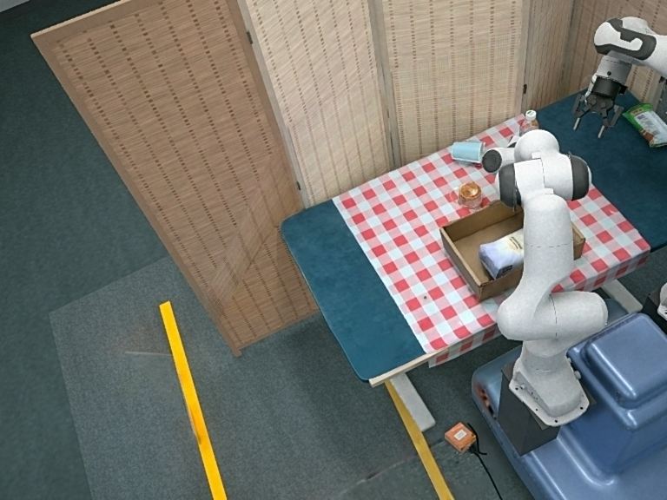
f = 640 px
Has the light blue mug at (466,151) got more than 4 meters of space between it and the camera?
A: No
B: Yes
Answer: A
How do pixel (282,29) and pixel (247,298) compare, which is closer to the camera?
A: pixel (282,29)
B: pixel (247,298)
Answer: A
Can you tell how far pixel (657,457) is from the camera?
A: 0.60 meters
B: 0.90 meters
C: 2.05 meters
D: 1.36 meters
Answer: C
Check: the orange box at (457,438) nearer than 4 meters to camera?
A: Yes
B: No
Answer: A
What depth would a depth sensor at the camera report for pixel (182,230)?
A: 0.91 meters
B: 1.40 meters
C: 0.59 meters
D: 2.16 meters
Answer: D
Where along the depth axis is pixel (496,41), counting from the camera?
A: 0.62 meters
B: 1.17 meters
C: 2.21 meters
Answer: C
